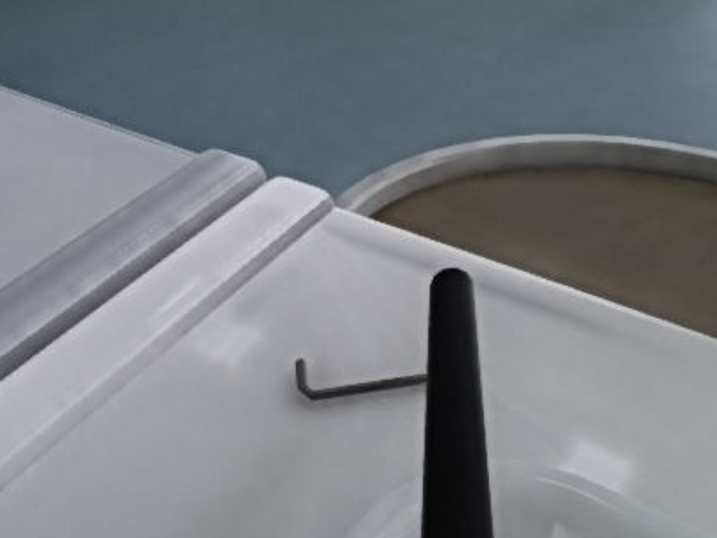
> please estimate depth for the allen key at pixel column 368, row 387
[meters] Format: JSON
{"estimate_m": 0.209}
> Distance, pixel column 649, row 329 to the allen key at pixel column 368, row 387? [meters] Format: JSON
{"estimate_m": 0.078}
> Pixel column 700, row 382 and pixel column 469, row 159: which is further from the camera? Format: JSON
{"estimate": "pixel column 469, row 159"}
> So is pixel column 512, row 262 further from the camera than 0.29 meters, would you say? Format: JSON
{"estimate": true}
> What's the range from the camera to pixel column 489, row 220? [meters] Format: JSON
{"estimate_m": 0.723}
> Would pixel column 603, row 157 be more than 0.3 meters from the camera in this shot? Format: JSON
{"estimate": true}
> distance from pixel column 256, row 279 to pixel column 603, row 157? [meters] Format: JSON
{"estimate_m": 0.582}
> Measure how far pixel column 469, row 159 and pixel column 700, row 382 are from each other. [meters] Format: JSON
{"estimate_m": 0.580}
